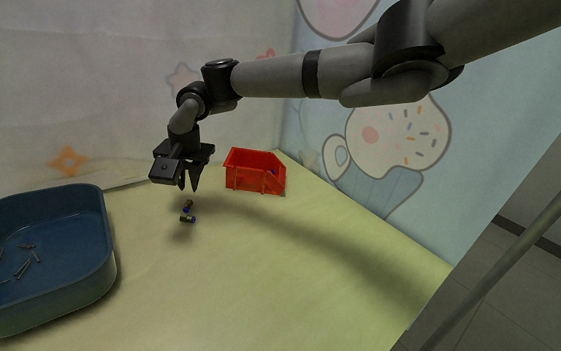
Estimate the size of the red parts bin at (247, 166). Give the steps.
Real span ~ 16.3 cm
Opposite edges: (225, 167), (285, 175)
Span in the image = sqrt((285 - 225)**2 + (175 - 167)**2) = 61 px
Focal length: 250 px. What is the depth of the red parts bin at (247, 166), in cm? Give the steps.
Distance = focal length * real span / span in the image = 250 * 16.3 / 61 = 66.8 cm
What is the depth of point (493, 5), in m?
0.185
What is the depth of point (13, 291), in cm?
35.8
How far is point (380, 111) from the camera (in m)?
0.550
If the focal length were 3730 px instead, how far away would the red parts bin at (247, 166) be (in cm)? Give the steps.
Distance = focal length * real span / span in the image = 3730 * 16.3 / 61 = 996.7 cm
